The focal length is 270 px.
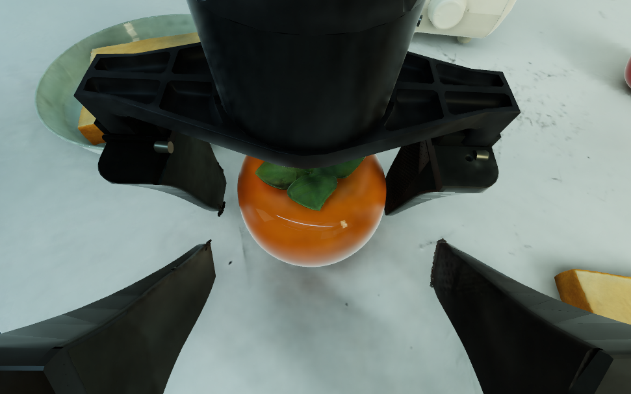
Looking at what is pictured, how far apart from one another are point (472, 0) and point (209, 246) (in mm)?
301

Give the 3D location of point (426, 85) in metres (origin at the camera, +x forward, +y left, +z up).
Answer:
(0.093, -0.038, 0.038)

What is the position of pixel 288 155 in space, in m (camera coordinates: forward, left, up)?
(0.078, 0.008, 0.012)

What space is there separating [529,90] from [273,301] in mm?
302

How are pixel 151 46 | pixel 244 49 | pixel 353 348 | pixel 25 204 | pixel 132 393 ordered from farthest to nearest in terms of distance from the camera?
pixel 151 46 > pixel 25 204 > pixel 353 348 > pixel 132 393 > pixel 244 49

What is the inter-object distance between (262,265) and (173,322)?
74 mm

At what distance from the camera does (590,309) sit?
0.141 m

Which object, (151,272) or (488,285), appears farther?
(151,272)

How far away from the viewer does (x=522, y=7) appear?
1.151ft

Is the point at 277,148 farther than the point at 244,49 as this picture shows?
Yes

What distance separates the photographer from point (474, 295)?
3.64 inches

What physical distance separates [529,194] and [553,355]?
17.6 cm

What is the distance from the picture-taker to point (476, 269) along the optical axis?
0.306 ft

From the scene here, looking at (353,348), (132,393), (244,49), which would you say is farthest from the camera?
(353,348)

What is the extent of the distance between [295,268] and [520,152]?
0.203 metres

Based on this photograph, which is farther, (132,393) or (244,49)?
(132,393)

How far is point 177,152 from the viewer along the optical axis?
11.2 centimetres

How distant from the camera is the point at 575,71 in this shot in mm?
279

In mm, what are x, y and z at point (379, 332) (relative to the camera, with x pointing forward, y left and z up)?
(149, -35, -74)

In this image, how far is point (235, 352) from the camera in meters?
0.143

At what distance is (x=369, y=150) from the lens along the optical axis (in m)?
0.085

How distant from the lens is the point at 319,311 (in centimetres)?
15.4

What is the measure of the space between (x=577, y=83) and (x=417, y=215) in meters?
0.243
